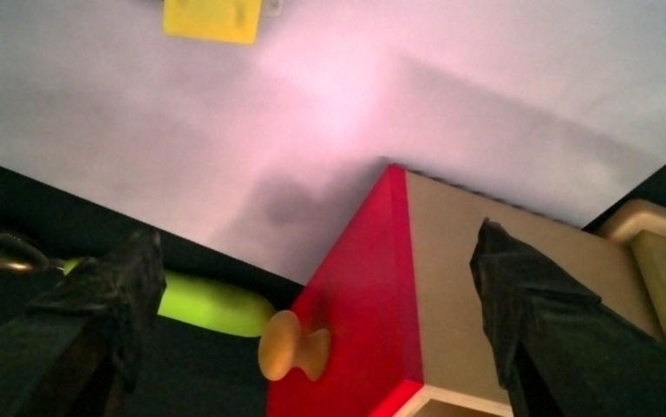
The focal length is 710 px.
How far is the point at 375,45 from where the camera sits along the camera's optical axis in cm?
22.0

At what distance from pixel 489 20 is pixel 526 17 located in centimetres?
1.1

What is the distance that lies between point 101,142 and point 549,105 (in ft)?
0.51

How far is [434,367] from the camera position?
19.5cm

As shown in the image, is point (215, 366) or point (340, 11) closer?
point (340, 11)

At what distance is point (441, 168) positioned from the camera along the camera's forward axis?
256 millimetres

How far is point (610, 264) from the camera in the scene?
26.4cm

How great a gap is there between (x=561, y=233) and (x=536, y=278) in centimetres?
15.6

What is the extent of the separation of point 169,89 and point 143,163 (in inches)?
1.41

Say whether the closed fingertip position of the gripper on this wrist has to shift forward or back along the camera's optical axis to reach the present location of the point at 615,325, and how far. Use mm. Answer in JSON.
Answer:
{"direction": "back", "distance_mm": 38}

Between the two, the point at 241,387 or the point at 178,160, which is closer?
the point at 178,160

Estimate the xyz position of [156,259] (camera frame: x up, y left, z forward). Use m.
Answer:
(-0.010, 0.034, 0.136)

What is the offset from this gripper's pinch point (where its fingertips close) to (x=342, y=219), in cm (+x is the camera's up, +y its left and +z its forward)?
(0.0, -0.7, 13.4)

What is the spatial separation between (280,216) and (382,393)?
0.10 m

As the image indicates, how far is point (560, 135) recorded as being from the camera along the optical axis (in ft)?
0.80

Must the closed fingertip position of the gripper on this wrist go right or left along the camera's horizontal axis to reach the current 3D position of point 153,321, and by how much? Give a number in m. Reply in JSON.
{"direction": "left", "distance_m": 0.032}

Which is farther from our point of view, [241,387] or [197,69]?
[241,387]

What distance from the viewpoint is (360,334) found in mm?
225

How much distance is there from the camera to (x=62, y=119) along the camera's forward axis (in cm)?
24.2

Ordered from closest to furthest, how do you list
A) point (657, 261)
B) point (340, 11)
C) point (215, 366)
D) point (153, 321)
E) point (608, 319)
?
point (608, 319) < point (153, 321) < point (340, 11) < point (657, 261) < point (215, 366)

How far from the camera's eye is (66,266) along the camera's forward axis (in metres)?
0.29

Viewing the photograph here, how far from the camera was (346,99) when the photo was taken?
0.769 feet

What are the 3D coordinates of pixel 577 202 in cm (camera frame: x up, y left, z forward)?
(0.2, -9.2, 26.7)

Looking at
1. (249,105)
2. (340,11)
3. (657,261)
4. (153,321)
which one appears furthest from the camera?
(657,261)

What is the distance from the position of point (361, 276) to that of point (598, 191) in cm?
9.7

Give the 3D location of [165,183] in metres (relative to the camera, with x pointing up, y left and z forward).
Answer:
(0.009, 0.062, 0.263)

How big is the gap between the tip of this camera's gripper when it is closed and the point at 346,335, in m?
0.10
